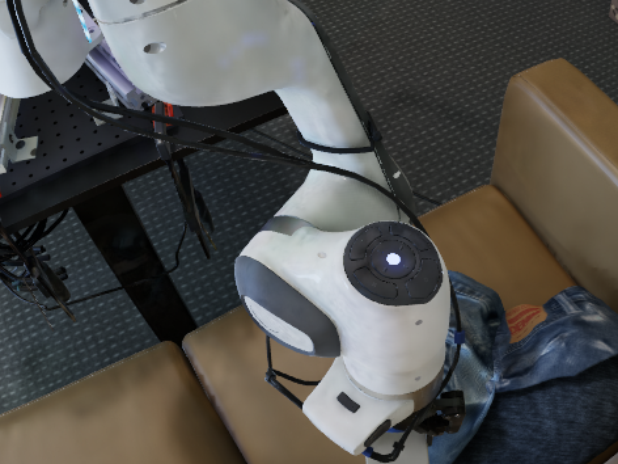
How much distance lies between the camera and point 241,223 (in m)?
1.662

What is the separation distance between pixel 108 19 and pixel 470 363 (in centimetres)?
61.2

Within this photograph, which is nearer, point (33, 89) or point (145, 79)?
point (145, 79)

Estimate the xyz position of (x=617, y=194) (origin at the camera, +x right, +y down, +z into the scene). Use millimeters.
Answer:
(401, -43, 780)

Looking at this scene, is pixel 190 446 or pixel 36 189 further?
pixel 190 446

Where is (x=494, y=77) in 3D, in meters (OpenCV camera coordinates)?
(0.559, -0.465, 1.871)

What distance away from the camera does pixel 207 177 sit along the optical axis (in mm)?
1760

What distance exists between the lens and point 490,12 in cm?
205.5

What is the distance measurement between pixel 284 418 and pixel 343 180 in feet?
1.564

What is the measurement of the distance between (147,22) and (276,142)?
146.5 centimetres

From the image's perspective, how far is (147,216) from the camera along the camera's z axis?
1.696m

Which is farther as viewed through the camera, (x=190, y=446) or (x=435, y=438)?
(x=190, y=446)

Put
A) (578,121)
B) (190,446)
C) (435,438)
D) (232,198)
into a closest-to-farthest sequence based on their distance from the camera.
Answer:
(435,438)
(578,121)
(190,446)
(232,198)

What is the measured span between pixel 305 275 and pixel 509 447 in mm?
455

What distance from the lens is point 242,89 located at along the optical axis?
1.297 ft

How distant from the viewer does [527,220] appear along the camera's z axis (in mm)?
1045

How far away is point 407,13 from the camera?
6.845 feet

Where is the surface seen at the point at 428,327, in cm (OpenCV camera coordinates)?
(8.3, 6.8, 45.0)

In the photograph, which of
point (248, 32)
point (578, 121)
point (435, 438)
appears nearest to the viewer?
point (248, 32)

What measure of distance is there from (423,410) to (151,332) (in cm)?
103.3

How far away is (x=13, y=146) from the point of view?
2.674ft

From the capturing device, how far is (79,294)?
156.4cm

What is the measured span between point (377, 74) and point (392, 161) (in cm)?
145.2
